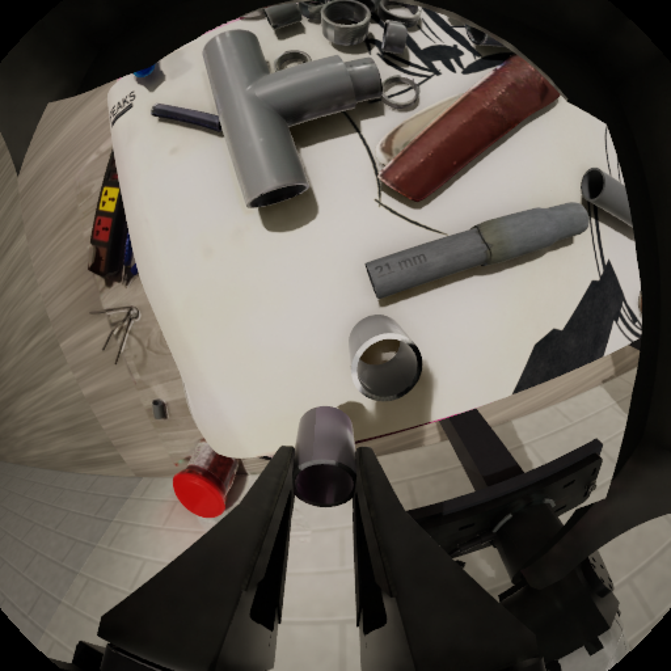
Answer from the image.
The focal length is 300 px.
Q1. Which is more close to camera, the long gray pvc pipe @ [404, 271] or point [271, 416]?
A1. Pretty sure it's the long gray pvc pipe @ [404, 271].

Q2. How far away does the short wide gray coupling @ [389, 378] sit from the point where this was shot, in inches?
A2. Roughly 6in.

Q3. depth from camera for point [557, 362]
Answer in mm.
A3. Estimated at 184mm.

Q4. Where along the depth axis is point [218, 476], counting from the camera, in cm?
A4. I'd say 47cm.

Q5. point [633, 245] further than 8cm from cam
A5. Yes.

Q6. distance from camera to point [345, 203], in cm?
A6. Close to 16cm.

